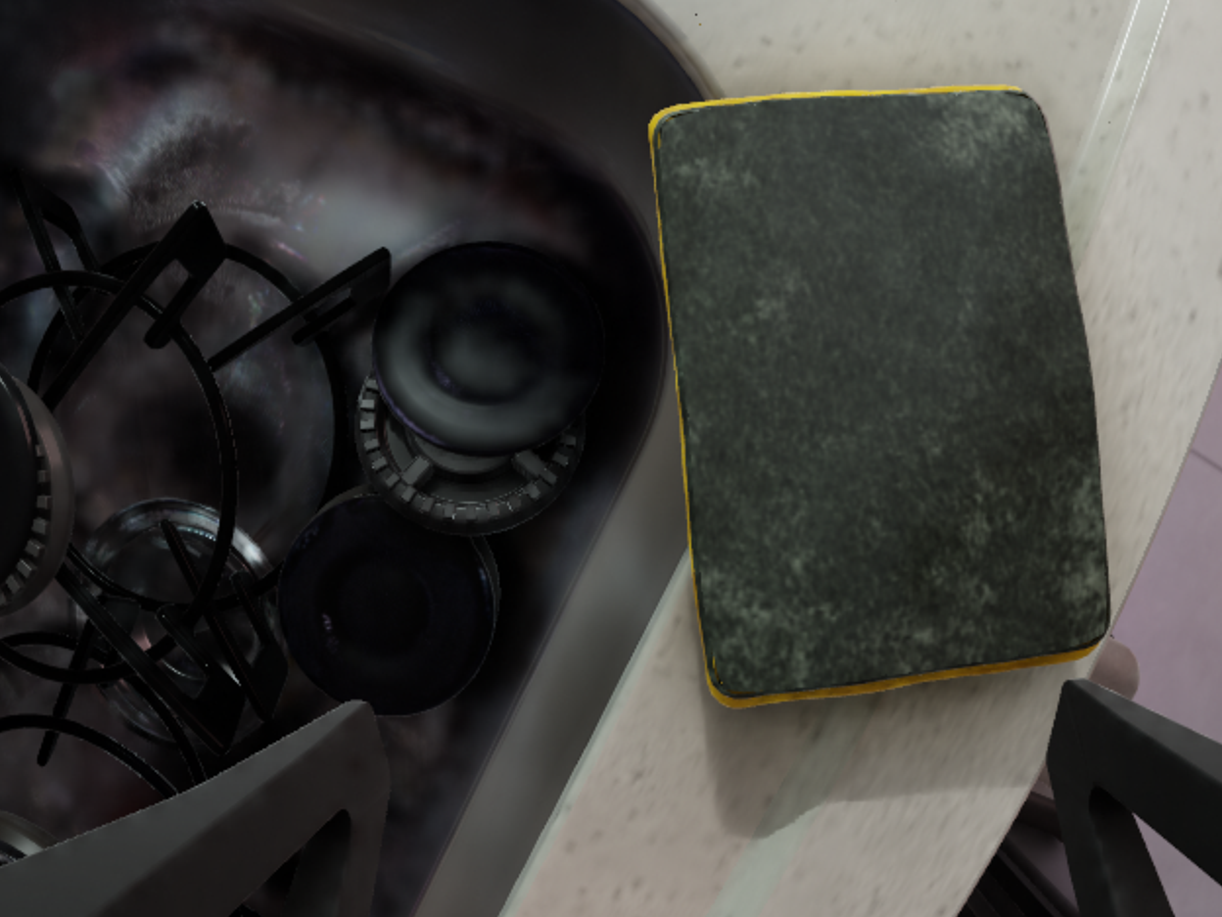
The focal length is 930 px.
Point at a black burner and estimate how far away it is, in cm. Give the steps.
Pixel: (465, 492)
Edge pixels: (356, 442), (569, 481)
Size in the image = √((569 - 356)² + (481 - 442)²) = 217 px
Actual size ≈ 6.8 cm
Distance from the camera = focal length · actual size / size in the image = 930 · 6.8 / 217 = 29.1 cm
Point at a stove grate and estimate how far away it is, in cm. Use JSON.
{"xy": [194, 251], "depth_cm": 23.7}
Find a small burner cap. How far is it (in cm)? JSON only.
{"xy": [351, 618], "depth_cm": 28.8}
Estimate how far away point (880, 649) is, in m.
0.160
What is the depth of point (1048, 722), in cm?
18.3
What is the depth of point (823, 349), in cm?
16.2
